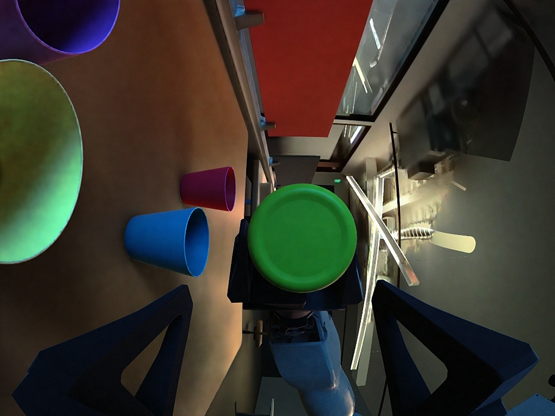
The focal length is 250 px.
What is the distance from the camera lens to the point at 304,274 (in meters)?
0.116

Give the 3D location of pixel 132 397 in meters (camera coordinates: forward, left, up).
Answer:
(0.051, 0.045, -0.059)

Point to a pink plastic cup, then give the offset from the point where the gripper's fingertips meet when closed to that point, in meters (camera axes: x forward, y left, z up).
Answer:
(221, 181), offset (0.270, 0.090, 0.082)

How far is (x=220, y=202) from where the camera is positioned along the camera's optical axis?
1.267 feet

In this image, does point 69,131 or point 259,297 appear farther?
point 259,297

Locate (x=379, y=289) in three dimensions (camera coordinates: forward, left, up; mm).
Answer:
(101, -46, -37)

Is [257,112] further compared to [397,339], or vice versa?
[257,112]

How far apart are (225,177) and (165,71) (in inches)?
7.63

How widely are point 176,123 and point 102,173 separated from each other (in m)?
0.195

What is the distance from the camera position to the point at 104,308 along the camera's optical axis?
0.637 feet

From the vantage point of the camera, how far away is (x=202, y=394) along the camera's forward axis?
17.17 inches

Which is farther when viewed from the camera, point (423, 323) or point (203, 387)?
point (203, 387)

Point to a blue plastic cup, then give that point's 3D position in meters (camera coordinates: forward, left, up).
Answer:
[170, 245], at (0.226, 0.106, -0.037)

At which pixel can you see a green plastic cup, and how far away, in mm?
[301,236], 118 mm

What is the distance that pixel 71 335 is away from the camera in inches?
5.56

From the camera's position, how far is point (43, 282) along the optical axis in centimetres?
12.2

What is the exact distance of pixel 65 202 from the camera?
3.47 inches

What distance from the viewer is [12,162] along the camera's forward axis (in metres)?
0.085

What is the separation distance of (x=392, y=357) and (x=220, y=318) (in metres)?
0.643

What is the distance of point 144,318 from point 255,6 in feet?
2.162
